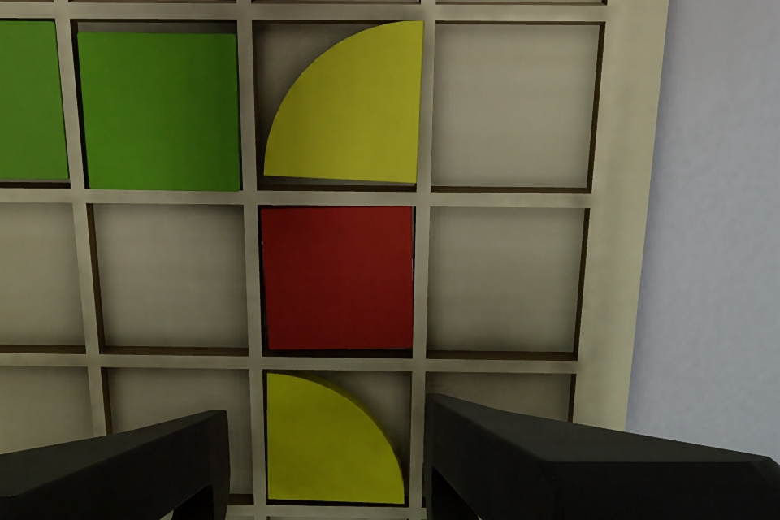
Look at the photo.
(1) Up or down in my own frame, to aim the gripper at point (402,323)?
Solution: For pointing at point (402,323), the required vertical shift in the gripper frame is up.
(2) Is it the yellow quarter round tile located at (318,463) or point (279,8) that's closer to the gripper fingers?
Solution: Go with the yellow quarter round tile located at (318,463).
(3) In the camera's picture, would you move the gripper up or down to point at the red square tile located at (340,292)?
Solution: It has to go up to point at the red square tile located at (340,292).
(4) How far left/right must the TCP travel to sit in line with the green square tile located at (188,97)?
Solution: Looks like 0.021 meters to the left.
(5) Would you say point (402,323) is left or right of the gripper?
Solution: I'm going with right.
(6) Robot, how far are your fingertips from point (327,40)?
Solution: That's about 0.065 meters.
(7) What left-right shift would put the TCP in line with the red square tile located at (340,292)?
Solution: From here, 0.002 meters to the right.
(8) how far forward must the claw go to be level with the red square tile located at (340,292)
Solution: Looks like 0.006 meters.
